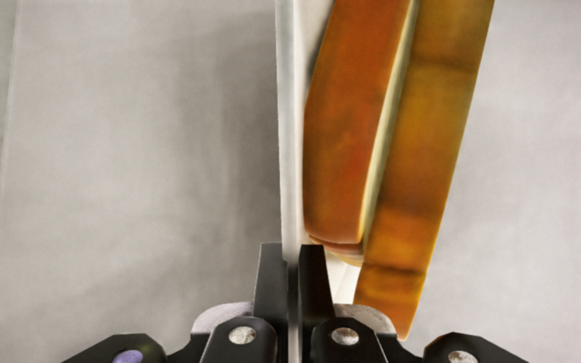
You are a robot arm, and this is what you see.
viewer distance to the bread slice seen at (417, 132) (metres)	0.123
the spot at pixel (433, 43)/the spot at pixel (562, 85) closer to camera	spot at pixel (433, 43)
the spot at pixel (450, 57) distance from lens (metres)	0.119
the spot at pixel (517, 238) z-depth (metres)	0.295
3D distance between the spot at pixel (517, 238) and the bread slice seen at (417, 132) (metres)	0.221
